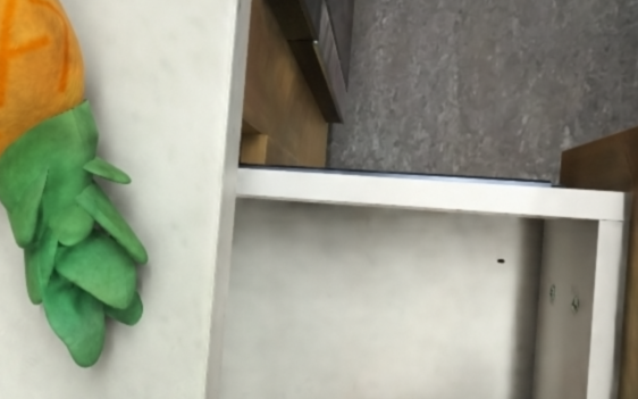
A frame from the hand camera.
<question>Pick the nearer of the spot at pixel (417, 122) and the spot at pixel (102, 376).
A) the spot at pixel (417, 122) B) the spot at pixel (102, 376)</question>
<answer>B) the spot at pixel (102, 376)</answer>
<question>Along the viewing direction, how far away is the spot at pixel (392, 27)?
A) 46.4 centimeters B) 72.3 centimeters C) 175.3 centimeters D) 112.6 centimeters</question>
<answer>D) 112.6 centimeters</answer>
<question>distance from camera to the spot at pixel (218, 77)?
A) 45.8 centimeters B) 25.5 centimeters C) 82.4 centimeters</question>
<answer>B) 25.5 centimeters</answer>
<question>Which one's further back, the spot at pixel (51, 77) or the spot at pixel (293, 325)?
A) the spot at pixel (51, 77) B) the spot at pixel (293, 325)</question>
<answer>B) the spot at pixel (293, 325)</answer>
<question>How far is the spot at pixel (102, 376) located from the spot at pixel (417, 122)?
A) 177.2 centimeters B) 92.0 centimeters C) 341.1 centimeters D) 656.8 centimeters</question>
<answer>B) 92.0 centimeters</answer>
